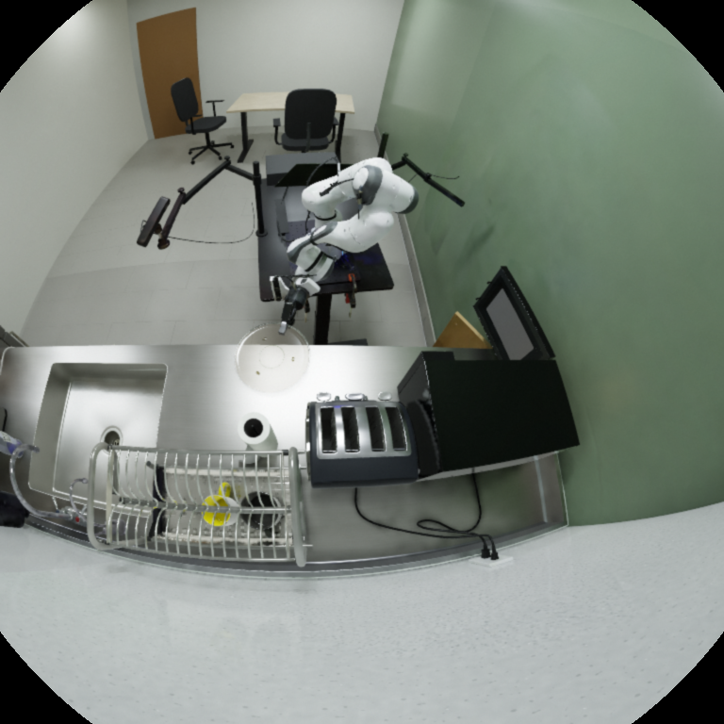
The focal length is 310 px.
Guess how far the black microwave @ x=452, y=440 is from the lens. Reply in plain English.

The distance from the camera to the black microwave @ x=452, y=440 is 706 mm.

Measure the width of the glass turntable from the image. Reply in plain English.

For the glass turntable, the width is 264 mm.

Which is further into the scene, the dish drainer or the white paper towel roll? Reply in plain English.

Comparing how far the dish drainer and the white paper towel roll are from the camera, the farther is the white paper towel roll.

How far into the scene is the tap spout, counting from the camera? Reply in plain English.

The distance from the camera to the tap spout is 541 mm.

